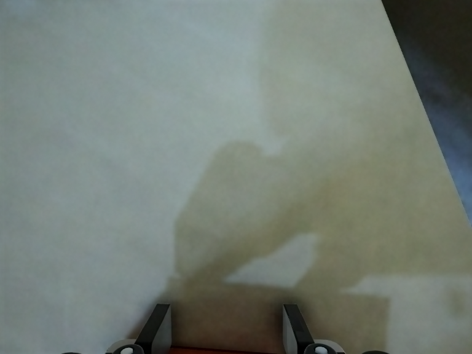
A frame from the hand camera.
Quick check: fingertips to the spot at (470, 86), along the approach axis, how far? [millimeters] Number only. 195
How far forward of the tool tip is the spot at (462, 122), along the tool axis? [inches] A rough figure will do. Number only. 9
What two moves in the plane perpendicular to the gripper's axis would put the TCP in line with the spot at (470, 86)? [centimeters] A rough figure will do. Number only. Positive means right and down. 29, -19
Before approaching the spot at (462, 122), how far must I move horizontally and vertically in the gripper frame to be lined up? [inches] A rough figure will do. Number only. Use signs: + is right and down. 12, -6
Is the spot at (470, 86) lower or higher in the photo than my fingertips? higher
